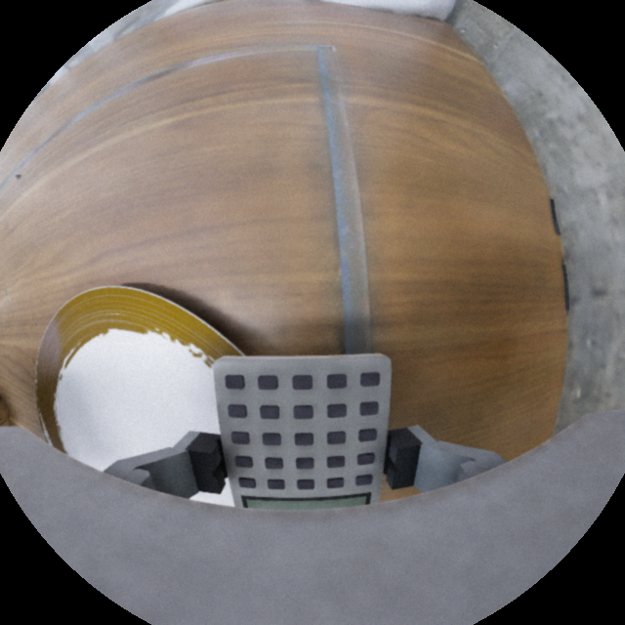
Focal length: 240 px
### Need depth of the surface at (370, 296) from the camera.
The camera is separated from the surface at (370, 296) by 129 millimetres.

### Need depth of the surface at (346, 199) from the camera.
The camera is separated from the surface at (346, 199) by 128 millimetres.

### Need depth of the surface at (464, 437) from the camera.
The camera is separated from the surface at (464, 437) by 132 millimetres.

### Need depth of the surface at (172, 417) from the camera.
The camera is separated from the surface at (172, 417) by 120 millimetres.

### Need depth of the surface at (199, 414) from the camera.
The camera is separated from the surface at (199, 414) by 121 millimetres.

### Need depth of the surface at (363, 390) from the camera.
The camera is separated from the surface at (363, 390) by 73 millimetres.

### Camera distance of the surface at (533, 234)?
The distance between the camera and the surface at (533, 234) comes out to 135 millimetres.

### Say how far the surface at (533, 234) is from the surface at (370, 296).
The real-world distance between the surface at (533, 234) and the surface at (370, 296) is approximately 164 millimetres.

